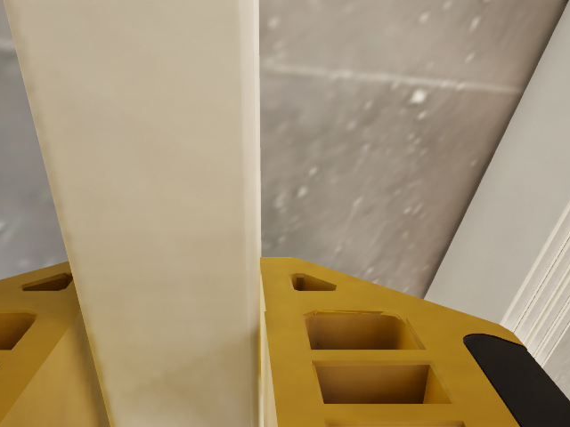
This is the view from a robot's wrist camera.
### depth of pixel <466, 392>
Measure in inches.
2.8 in.

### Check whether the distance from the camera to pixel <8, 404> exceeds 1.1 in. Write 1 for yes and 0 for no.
1

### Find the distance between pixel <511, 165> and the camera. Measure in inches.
13.6 in.

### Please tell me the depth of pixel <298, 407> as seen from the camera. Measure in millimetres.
68 mm.

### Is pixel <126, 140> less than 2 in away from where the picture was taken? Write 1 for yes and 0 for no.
0

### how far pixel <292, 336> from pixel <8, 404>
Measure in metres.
0.028 m.

